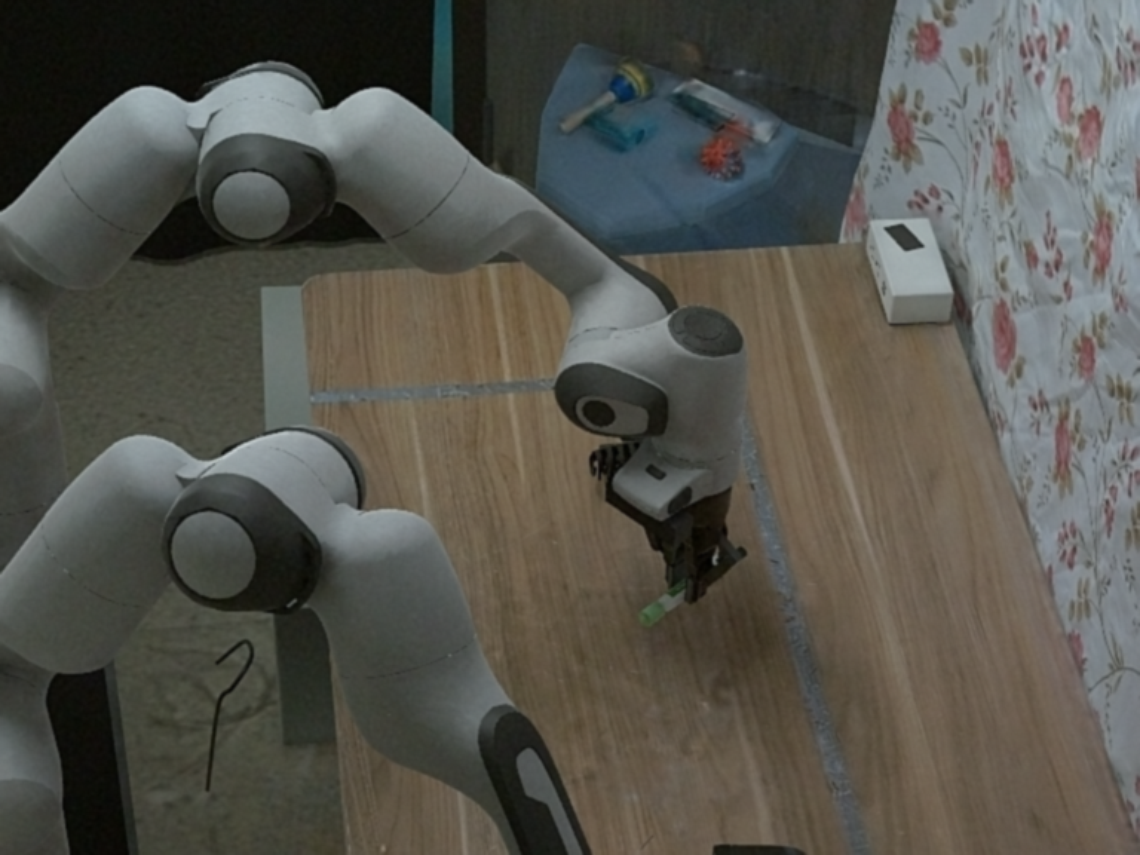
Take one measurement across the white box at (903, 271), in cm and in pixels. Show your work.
Real size ≈ 7.9 cm
Endpoints: (876, 280), (942, 260)
Apparent size = √((942 − 876)² + (280 − 260)²) = 69 px
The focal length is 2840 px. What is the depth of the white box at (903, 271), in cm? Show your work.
Depth = focal length × real size / apparent size = 2840 × 7.9 / 69 = 325.2 cm
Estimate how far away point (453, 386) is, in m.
3.147
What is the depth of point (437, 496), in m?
3.017
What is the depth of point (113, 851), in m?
3.087
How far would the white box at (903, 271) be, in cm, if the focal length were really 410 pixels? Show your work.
Depth = focal length × real size / apparent size = 410 × 7.9 / 69 = 46.9 cm
